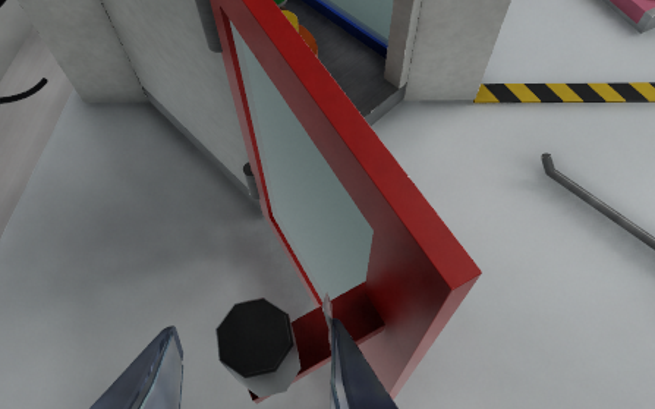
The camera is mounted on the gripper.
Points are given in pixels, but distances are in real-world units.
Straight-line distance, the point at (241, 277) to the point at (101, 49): 14.5 cm.
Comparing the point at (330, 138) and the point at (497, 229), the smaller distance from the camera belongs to the point at (330, 138).
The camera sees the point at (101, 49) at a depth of 27.3 cm.
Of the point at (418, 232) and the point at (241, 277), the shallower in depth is the point at (418, 232).
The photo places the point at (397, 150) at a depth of 29.7 cm.
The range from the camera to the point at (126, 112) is 31.2 cm.
